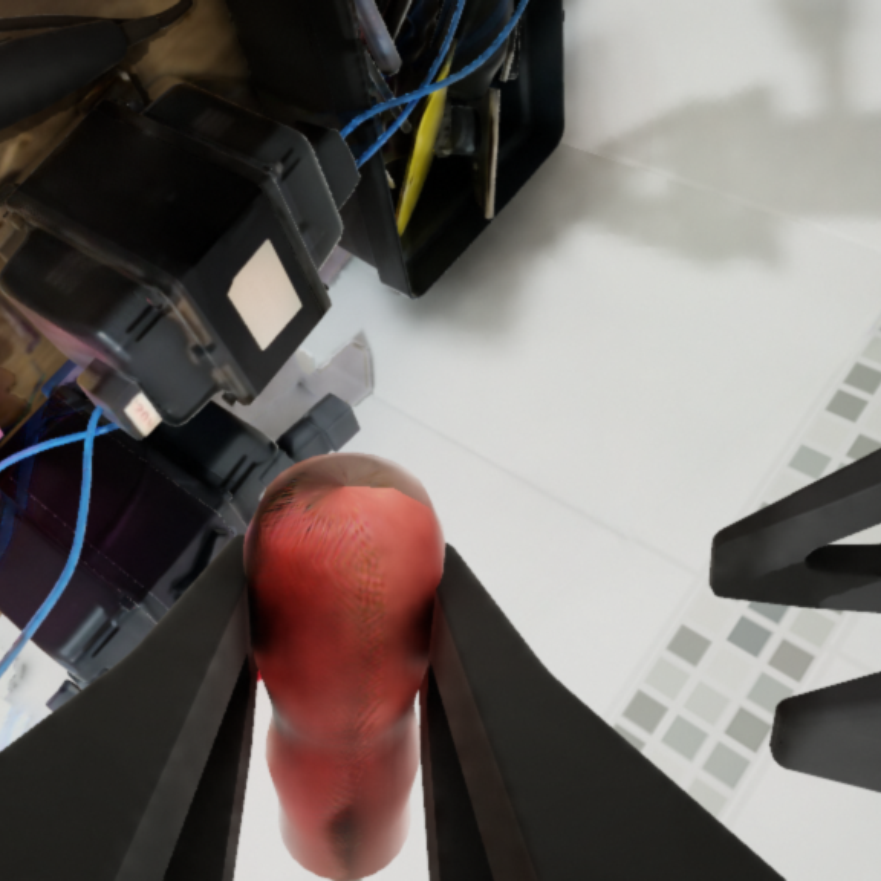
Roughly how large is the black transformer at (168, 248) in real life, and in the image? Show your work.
Real span: about 14.3 cm
Edges: (68, 358), (283, 125)
Apparent span = sqrt((283 - 68)^2 + (358 - 125)^2) = 317 px
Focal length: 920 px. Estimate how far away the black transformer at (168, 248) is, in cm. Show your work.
Depth = focal length * real span / apparent span = 920 * 14.3 / 317 = 41.5 cm
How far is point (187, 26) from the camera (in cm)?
46.3
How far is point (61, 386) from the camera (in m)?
0.497
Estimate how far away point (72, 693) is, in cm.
45.3
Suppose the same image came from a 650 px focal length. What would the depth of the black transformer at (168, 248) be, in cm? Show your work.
Depth = focal length * real span / apparent span = 650 * 14.3 / 317 = 29.3 cm
